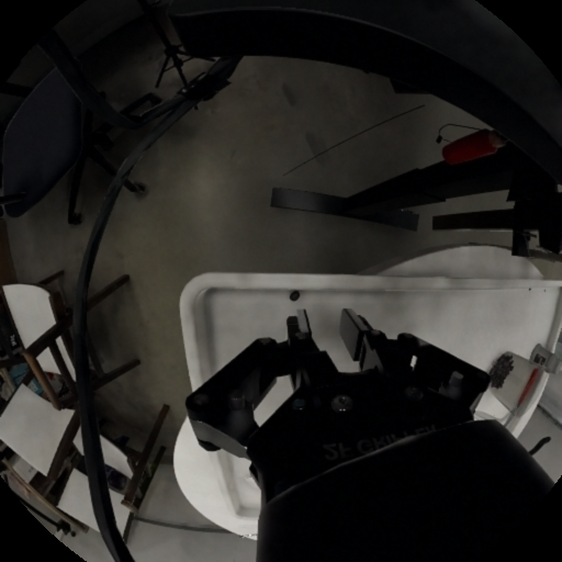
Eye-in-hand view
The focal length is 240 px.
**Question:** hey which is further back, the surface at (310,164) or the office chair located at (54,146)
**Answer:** surface at (310,164)

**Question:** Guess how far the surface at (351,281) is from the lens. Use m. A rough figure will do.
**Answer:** 0.18

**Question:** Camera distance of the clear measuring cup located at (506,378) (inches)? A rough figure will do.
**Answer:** 8

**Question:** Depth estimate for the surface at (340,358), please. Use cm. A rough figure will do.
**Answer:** 22

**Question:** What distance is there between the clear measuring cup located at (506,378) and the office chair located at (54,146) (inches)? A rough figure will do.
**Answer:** 44

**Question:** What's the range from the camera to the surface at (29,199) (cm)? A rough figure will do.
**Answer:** 40

